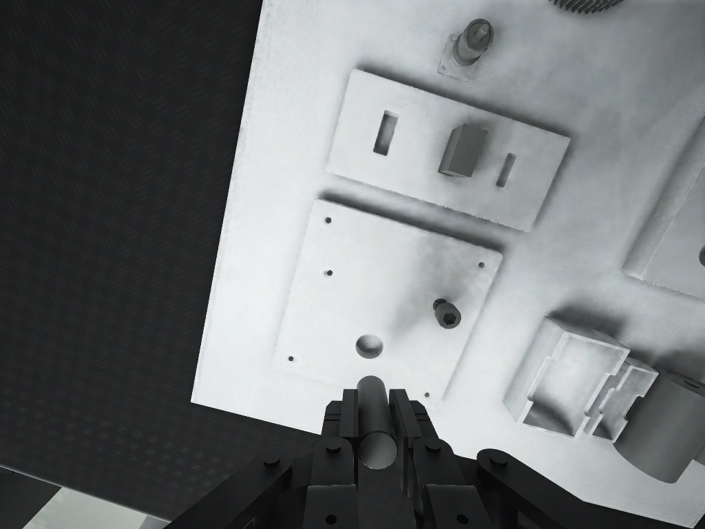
The z-distance from the camera to the point at column 658, row 318 is 191 millimeters.
Seen from the camera, the point at column 480, row 209 lies at a depth of 168 millimeters.
The camera is separated from the point at column 324, row 507 by 71 millimeters.
From where the picture was taken, the point at column 615, row 465 is about 221 millimeters away.
From the lens, the point at column 637, row 269 is about 174 millimeters away.
Relative to the camera, the point at column 644, row 343 sits at a depth of 196 millimeters.
The point at column 184, row 126 lies at roughly 173 millimeters from the camera.
